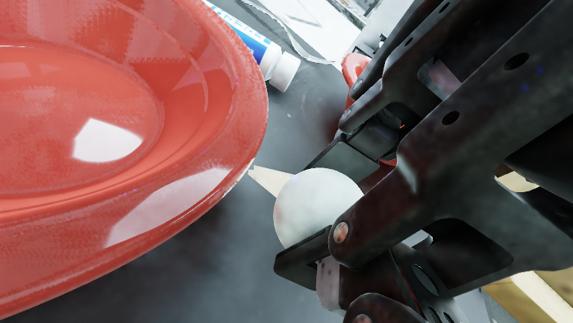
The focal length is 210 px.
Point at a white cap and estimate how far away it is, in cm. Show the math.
Pixel: (289, 67)
Opposite edges: (276, 88), (293, 56)
Size in pixels = sqrt((293 - 276)**2 + (88 - 56)**2) = 36 px
Actual size ~ 3.1 cm
Depth = focal length * actual size / size in pixels = 210 * 3.1 / 36 = 18.1 cm
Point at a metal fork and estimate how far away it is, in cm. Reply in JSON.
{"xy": [316, 60], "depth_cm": 28.8}
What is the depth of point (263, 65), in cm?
17.7
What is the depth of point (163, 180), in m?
0.057
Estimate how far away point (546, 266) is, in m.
0.036
